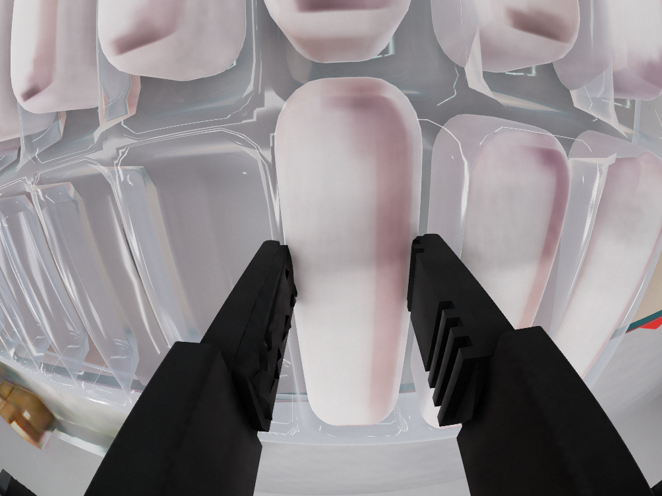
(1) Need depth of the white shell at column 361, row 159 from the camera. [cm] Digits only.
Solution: 5.2
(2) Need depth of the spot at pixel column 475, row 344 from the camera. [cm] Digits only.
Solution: 3.4
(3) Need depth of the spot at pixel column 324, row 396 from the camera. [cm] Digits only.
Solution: 8.2
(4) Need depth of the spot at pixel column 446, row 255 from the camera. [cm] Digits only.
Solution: 5.6
